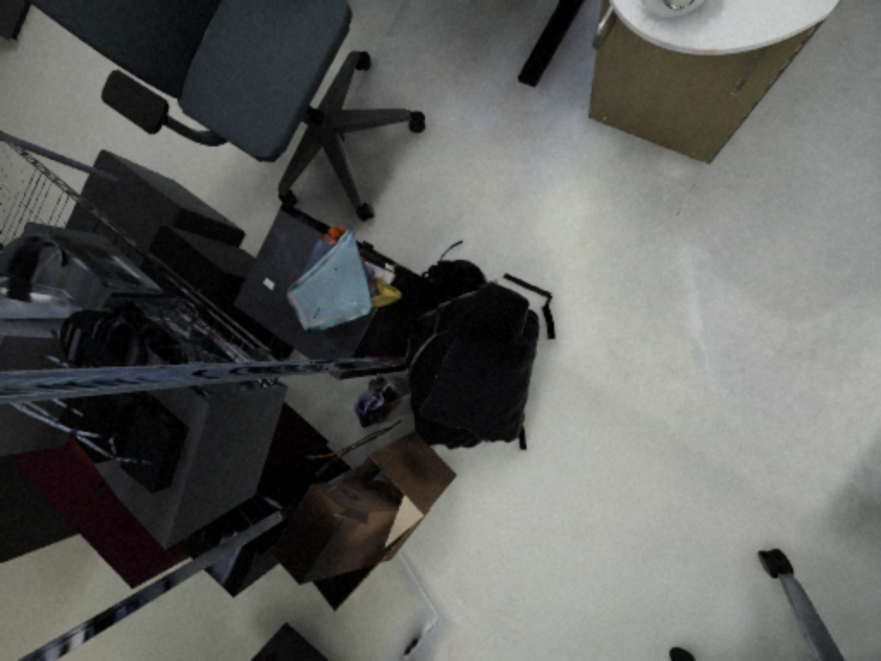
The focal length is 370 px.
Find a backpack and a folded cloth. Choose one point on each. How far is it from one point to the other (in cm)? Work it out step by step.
Backpack: at (451, 386), depth ≈ 88.4 cm
Folded cloth: at (324, 302), depth ≈ 85.0 cm
Difference across the image ≈ 35.9 cm
Depth difference = 88.4 - 85.0 = 3.4 cm
Distance = √(difference across the image² + depth difference²) = √(35.9² + 3.4²) = 36.1 cm
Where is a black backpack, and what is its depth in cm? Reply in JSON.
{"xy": [462, 281], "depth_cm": 101.5}
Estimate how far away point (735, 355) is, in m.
1.050
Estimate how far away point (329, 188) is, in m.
1.515
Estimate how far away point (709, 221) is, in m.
1.088
